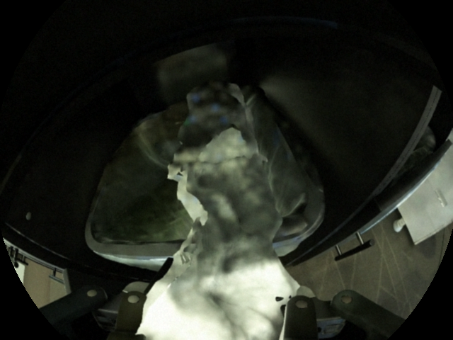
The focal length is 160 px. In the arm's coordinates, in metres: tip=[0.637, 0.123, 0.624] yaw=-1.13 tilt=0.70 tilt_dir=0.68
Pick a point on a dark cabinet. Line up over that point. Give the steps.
Dark cabinet: at (353, 227)
Going straight down, the gripper lands at: (254, 278)
Gap right in the image ≈ 0.169 m
Gap up in the image ≈ 0.037 m
Image right, in the arm's axes = (cos(yaw), sin(yaw)) = (cos(-1.13), sin(-1.13)) = (0.427, -0.904)
Image up, in the arm's axes = (-sin(yaw), cos(yaw)) = (0.904, 0.427)
Move = gap right × image right + gap up × image up = 0.169 × (0.427, -0.904) + 0.037 × (0.904, 0.427) = (0.106, -0.137) m
New position = tip + move = (0.637, 0.123) + (0.106, -0.137) = (0.743, -0.014) m
Distance to move = √(0.106² + (-0.137)²) = 0.173 m
Already lined up (within 0.02 m)? 0.173 ≥ 0.02, so no
